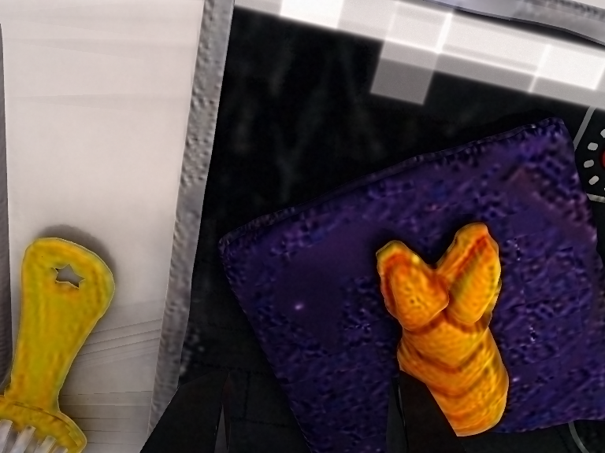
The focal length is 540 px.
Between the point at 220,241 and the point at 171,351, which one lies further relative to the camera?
the point at 171,351

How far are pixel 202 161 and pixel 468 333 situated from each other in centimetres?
8.7

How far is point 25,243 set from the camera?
0.549ft

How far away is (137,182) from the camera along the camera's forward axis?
0.159 metres

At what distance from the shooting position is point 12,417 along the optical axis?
178mm

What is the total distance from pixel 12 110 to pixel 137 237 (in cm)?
4.9

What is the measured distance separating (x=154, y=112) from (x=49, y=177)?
3.8 centimetres

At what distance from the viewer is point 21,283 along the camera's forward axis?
16.9cm

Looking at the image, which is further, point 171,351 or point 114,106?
point 171,351

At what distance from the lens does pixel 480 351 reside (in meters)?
0.150

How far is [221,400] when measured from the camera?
4.89 inches

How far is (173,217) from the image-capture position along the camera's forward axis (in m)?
0.164

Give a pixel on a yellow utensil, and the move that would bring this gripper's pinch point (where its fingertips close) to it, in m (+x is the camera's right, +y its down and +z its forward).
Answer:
(35,402), offset (-0.089, 0.012, 0.039)

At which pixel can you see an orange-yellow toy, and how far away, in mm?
(457, 348), 147 mm

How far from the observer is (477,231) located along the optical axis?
0.142m

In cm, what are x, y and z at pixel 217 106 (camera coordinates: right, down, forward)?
(-2.3, -3.2, 14.4)

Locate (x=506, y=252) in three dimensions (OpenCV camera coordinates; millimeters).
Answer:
(57, 7, 153)

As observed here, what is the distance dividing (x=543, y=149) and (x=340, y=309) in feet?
0.233
